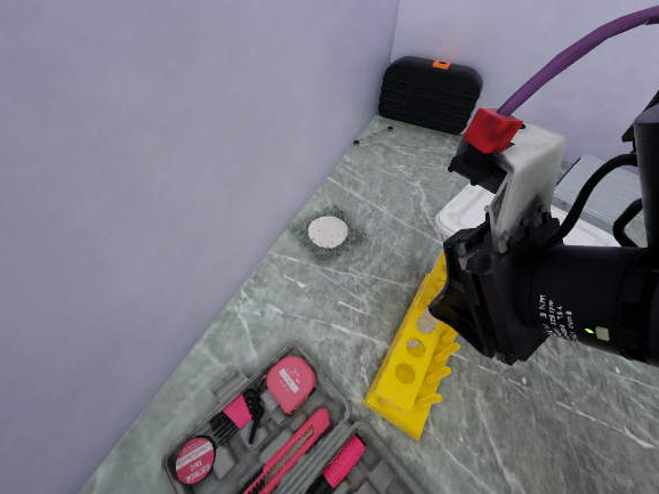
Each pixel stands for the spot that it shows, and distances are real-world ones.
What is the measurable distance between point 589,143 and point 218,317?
0.95 metres

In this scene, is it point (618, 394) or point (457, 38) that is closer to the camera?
point (618, 394)

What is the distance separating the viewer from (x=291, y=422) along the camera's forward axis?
31.9cm

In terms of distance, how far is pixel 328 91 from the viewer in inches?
18.81

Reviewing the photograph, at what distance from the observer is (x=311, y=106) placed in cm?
44.3

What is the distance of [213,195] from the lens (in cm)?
31.6

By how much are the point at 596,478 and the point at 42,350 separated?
1.924 ft

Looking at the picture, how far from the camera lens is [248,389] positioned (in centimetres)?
33.7

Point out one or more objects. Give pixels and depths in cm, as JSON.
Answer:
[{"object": "pink handled screwdriver", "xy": [324, 483], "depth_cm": 27.5}, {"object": "red utility knife", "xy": [271, 479], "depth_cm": 27.9}, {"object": "red tape measure", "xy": [288, 377], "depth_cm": 33.5}, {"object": "black tool case", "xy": [403, 82], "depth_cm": 68.4}, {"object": "yellow test tube rack", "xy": [402, 377], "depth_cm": 34.7}]

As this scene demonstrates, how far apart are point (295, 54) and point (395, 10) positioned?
0.45 m

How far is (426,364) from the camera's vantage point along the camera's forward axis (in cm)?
28.5

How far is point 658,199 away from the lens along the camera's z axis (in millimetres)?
92

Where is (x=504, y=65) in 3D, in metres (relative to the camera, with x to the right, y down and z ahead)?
(0.417, -0.430, 0.630)

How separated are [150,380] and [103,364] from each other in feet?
0.28

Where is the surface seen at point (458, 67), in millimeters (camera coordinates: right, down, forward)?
(311, -429, 638)

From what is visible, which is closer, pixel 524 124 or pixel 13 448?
pixel 524 124

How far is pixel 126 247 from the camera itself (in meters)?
0.24

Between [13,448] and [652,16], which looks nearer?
[652,16]
